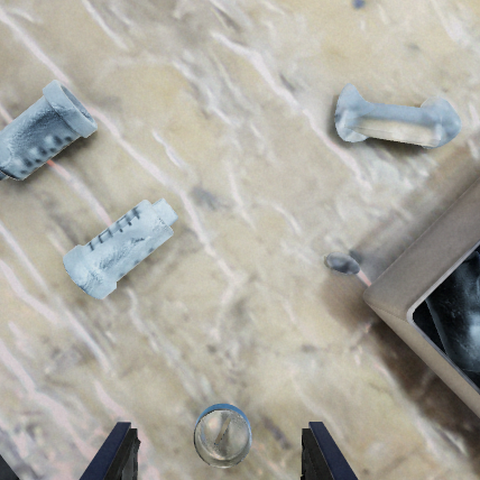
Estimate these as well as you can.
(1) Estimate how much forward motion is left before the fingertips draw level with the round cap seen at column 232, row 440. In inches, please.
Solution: 0.8 inches
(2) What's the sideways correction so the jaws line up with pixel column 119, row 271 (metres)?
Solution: 0.029 metres left
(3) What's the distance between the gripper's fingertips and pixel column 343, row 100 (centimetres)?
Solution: 11.1 centimetres
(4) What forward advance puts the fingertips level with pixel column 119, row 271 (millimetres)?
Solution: 10 millimetres
